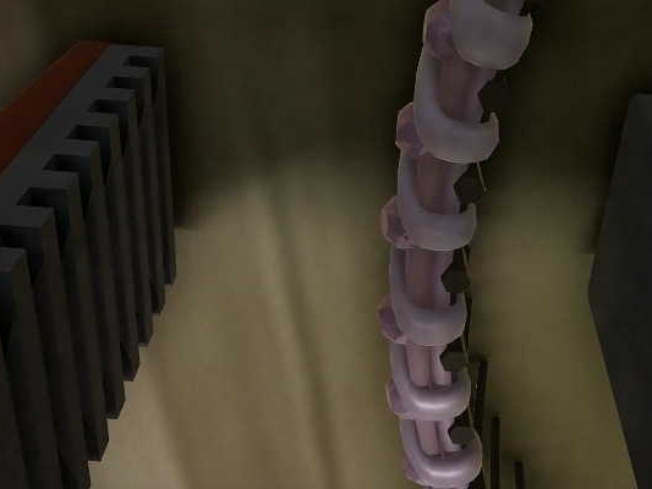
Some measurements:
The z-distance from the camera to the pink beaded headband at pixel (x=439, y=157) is 59 mm.
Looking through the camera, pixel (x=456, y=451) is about 73 mm away.
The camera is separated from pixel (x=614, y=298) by 67 mm.
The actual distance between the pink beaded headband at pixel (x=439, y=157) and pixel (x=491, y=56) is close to 7 mm.
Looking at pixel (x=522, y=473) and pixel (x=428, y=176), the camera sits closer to pixel (x=428, y=176).
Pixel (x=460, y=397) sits 69 mm from the camera.
